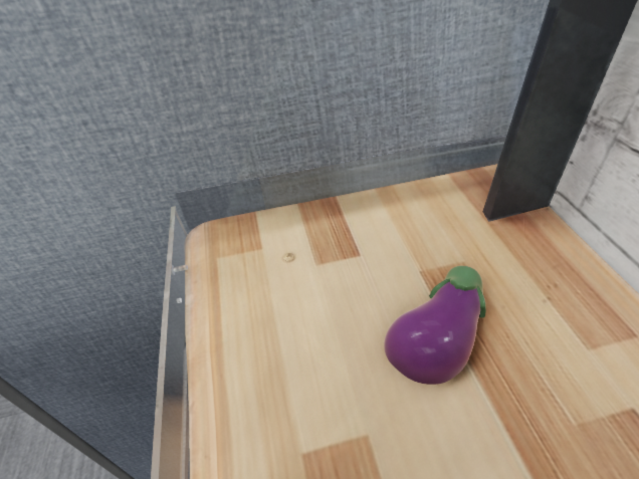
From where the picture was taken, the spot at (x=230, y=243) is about 277 mm away.
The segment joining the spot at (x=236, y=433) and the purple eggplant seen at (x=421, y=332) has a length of 98 mm.
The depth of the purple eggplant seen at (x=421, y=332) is 190 mm.
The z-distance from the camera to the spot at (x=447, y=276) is 233 mm.
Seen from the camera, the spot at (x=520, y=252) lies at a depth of 251 mm.
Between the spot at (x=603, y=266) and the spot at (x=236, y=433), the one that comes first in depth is the spot at (x=236, y=433).
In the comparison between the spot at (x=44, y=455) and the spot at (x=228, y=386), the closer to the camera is the spot at (x=228, y=386).
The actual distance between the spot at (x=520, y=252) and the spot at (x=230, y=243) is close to 190 mm.
